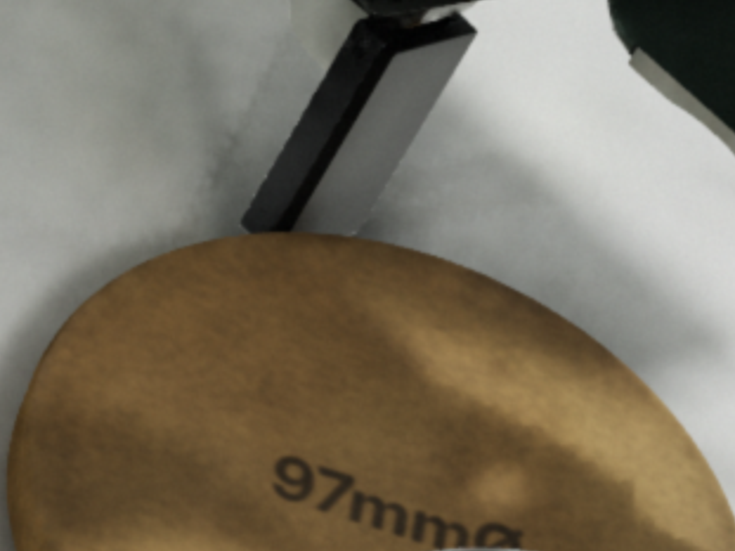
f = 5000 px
Q1. Work out how far the point at (237,303) is from the camera's viewpoint.
A1. The z-distance from the camera to the point at (237,303) is 66.3 cm.

Q2. i need the depth for the point at (119,282)
A2. From where the picture was taken, the point at (119,282) is about 65.9 cm away.

Q3. Find out if the point at (327,17) is farther than 50 cm from the camera
A3. yes

Q4. Tell me the distance from the viewpoint to the point at (705,17).
A4. The point at (705,17) has a depth from the camera of 63.2 cm.

Q5. distance from the point at (60,268) to the point at (46,244)?
A5. The direct distance between the point at (60,268) and the point at (46,244) works out to 0.4 cm.

Q6. does the point at (599,306) exceed 42 cm in distance from the camera
A6. yes

Q7. What is the distance between the point at (237,303) and the point at (327,17), measured point to point?
A7. The actual distance between the point at (237,303) and the point at (327,17) is close to 4.1 cm.

